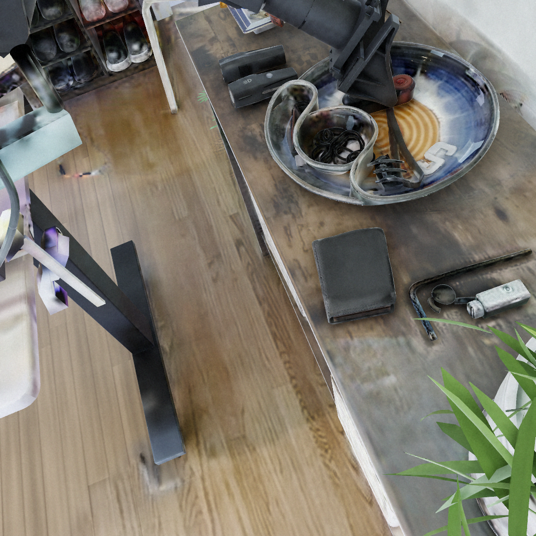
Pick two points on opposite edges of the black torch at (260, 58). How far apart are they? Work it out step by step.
Real size ≈ 10.1 cm
Edge pixels: (221, 71), (284, 51)
Size in the image = √((284 − 221)² + (71 − 51)²) = 66 px
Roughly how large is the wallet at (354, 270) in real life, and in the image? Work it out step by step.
Real size ≈ 10.4 cm
Edge pixels: (346, 231), (364, 318)
Size in the image = √((364 − 346)² + (318 − 231)²) = 89 px
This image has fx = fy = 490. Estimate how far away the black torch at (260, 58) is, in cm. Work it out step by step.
Depth = focal length × real size / size in the image = 490 × 10.1 / 66 = 75.0 cm
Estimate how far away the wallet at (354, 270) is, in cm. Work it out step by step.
Depth = focal length × real size / size in the image = 490 × 10.4 / 89 = 57.3 cm
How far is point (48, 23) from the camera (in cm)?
185.0
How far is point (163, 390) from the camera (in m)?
1.224
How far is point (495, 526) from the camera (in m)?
0.399
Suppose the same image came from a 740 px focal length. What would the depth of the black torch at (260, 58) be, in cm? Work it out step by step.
Depth = focal length × real size / size in the image = 740 × 10.1 / 66 = 113.2 cm
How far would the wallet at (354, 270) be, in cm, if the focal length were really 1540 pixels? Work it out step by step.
Depth = focal length × real size / size in the image = 1540 × 10.4 / 89 = 180.0 cm
